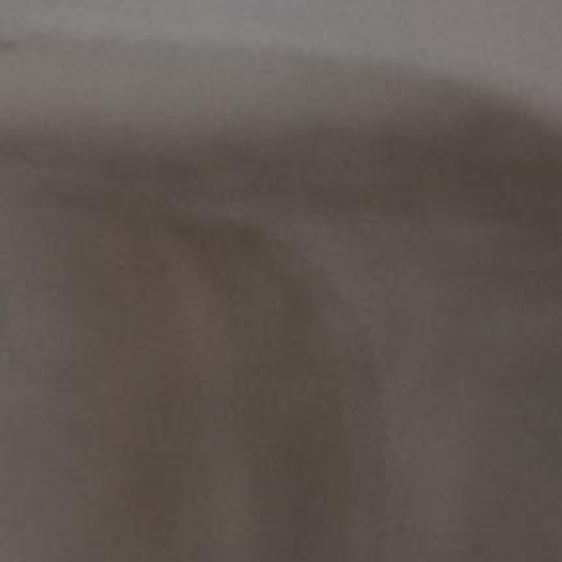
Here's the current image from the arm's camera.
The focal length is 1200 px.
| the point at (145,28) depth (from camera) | 9.0 inches |
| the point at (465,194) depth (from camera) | 10.8 inches |
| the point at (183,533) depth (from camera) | 13.9 inches |
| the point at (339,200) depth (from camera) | 12.3 inches |
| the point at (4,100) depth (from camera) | 11.9 inches |
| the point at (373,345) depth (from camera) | 12.6 inches |
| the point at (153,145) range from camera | 12.7 inches |
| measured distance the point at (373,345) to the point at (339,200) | 1.6 inches |
